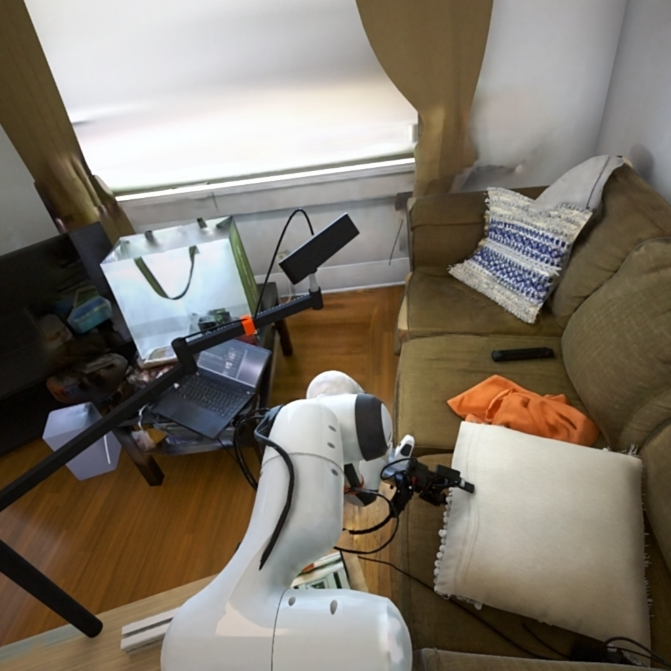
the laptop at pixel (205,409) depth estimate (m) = 1.64
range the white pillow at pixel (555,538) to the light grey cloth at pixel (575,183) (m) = 1.28
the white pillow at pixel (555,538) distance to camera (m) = 1.00
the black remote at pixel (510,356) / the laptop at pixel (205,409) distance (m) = 1.08
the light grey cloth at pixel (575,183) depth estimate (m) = 1.71
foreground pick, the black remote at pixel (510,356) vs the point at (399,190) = black remote at pixel (510,356)
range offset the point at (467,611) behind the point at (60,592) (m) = 0.26
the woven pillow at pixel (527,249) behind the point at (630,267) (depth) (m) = 0.39
